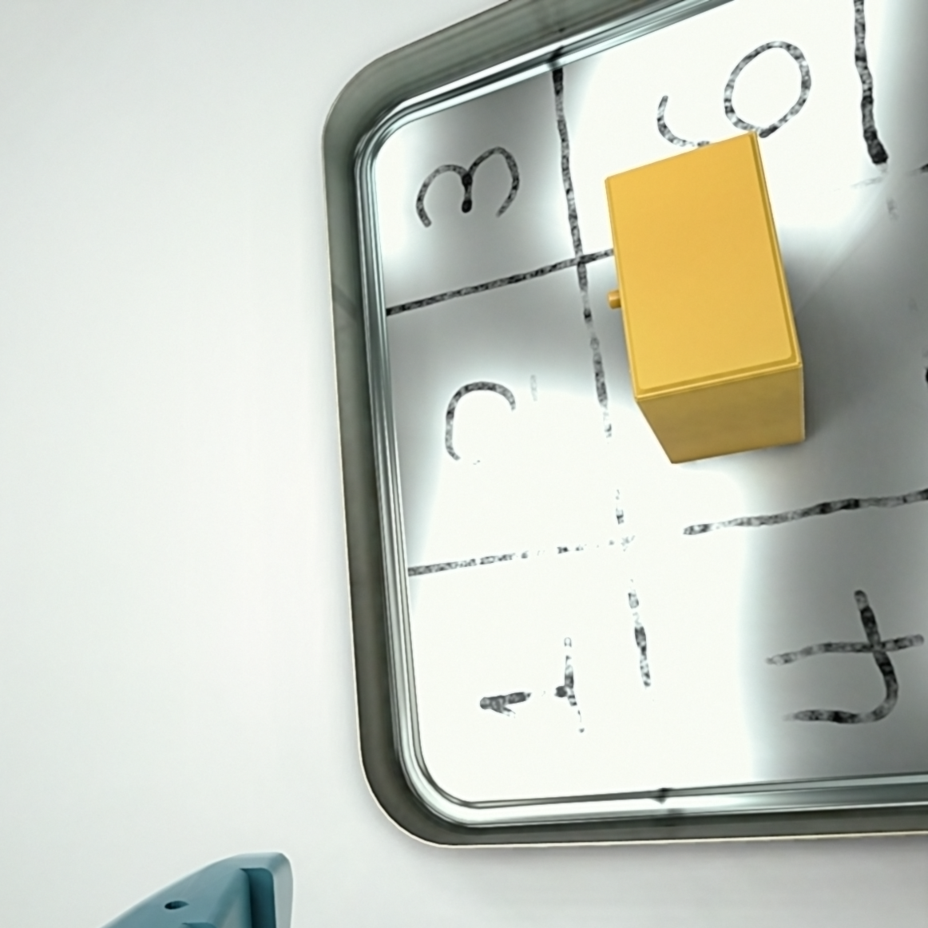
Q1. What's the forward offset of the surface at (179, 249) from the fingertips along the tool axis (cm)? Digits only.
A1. 16.7

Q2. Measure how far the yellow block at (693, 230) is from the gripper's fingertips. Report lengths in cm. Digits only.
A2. 10.1

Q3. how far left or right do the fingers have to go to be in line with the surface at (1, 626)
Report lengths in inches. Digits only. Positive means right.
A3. -4.6

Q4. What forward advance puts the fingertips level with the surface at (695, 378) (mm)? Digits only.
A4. 53

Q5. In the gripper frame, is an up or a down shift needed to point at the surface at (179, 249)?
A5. up

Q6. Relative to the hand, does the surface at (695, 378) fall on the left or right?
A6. right

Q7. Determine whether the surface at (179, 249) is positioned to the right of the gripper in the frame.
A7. No.

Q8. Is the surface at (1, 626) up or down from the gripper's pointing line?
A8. down

